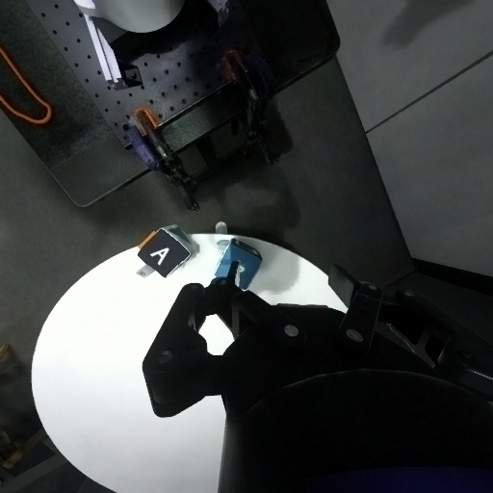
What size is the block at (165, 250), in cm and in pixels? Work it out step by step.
Actual size ~ 12.4 cm
Edges: (140, 276), (184, 232)
Size in the image = sqrt((184 - 140)**2 + (276 - 232)**2) = 62 px
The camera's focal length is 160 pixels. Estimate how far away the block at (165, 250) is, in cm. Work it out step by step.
Depth = focal length * actual size / size in the image = 160 * 12.4 / 62 = 32.0 cm
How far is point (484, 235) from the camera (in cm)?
79.6
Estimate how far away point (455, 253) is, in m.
0.956
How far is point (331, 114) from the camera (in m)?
1.037
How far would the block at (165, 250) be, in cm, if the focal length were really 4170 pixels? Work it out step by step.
Depth = focal length * actual size / size in the image = 4170 * 12.4 / 62 = 834.0 cm
